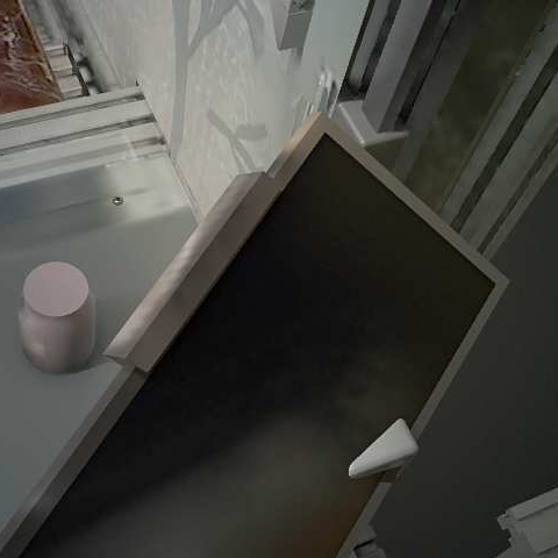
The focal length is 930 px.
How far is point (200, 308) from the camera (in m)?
0.347
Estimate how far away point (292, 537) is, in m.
0.371
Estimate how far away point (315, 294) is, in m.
0.376
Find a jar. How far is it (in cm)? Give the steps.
Location: (55, 323)
Endpoints: (18, 317), (95, 317)
Apparent size = 95 - 18 = 77 px
True size ~ 5.8 cm
Depth = focal length * true size / apparent size = 930 * 5.8 / 77 = 70.1 cm
